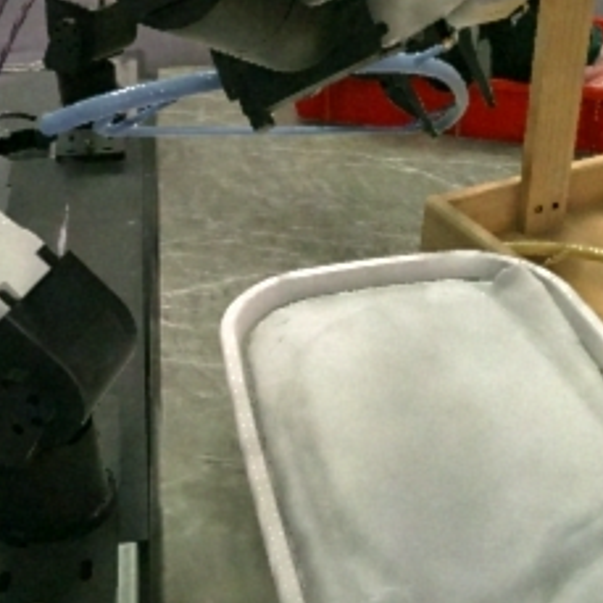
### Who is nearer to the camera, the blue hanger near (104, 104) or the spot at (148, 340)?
the blue hanger near (104, 104)

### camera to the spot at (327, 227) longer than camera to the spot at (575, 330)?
yes

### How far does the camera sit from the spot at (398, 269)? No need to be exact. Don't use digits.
sixty-eight centimetres

